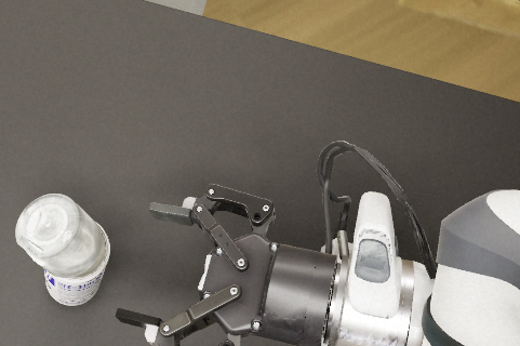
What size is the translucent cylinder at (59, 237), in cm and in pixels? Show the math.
Real span ≈ 7.5 cm
Opposite edges: (27, 206), (89, 267)
Span in the image = √((89 - 27)² + (267 - 206)²) = 87 px
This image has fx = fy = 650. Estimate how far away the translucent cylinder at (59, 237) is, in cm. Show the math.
Depth = focal length × real span / span in the image = 650 × 7.5 / 87 = 56.0 cm
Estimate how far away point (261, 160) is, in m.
0.83
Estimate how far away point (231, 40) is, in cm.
88.5
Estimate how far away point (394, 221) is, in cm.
83.6
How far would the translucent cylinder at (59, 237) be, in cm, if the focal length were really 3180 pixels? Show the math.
Depth = focal length × real span / span in the image = 3180 × 7.5 / 87 = 274.1 cm
